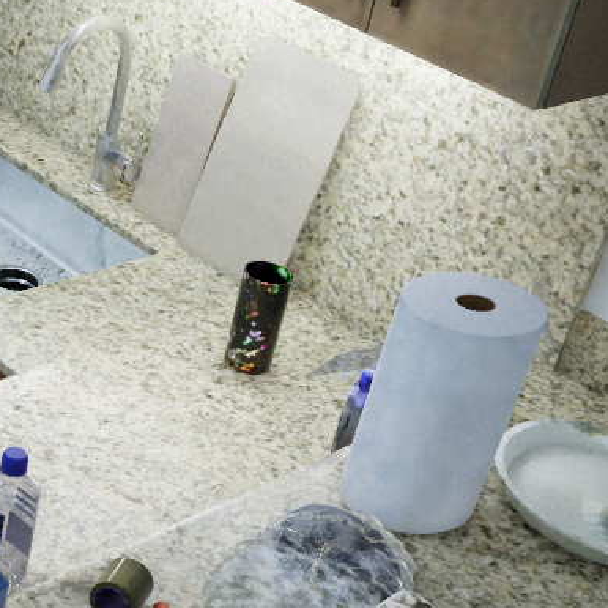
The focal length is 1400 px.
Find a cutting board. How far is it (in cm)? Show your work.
Pixel: (282, 174)
Edge pixels: (220, 272), (313, 55)
Span in pixels = sqrt((313 - 220)^2 + (272 - 55)^2) = 236 px
Actual span ≈ 41.0 cm
Depth = focal length * actual span / span in pixels = 1400 * 41.0 / 236 = 243.2 cm
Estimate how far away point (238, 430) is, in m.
2.015
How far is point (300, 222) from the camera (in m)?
2.315
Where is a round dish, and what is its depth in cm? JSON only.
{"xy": [599, 498], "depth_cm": 179.3}
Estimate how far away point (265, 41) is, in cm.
234.1
